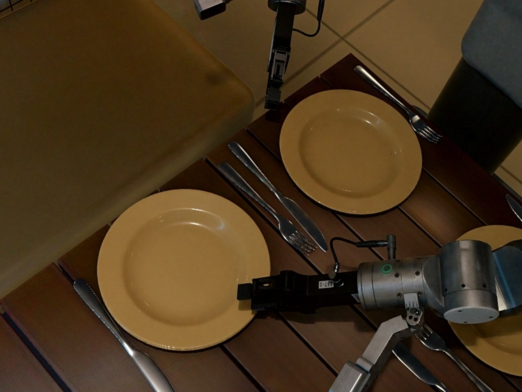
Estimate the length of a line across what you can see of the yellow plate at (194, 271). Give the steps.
Real size ≈ 22.4 cm
Edges: (154, 344), (210, 192)
Apparent size = √((210 - 154)² + (344 - 192)²) = 162 px
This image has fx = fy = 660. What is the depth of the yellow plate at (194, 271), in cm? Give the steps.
Depth = focal length · real size / apparent size = 660 · 22.4 / 162 = 91.3 cm
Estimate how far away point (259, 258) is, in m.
0.90
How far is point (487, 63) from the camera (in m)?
1.02
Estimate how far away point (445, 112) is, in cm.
116.4
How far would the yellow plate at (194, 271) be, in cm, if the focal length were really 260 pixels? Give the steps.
Depth = focal length · real size / apparent size = 260 · 22.4 / 162 = 36.0 cm
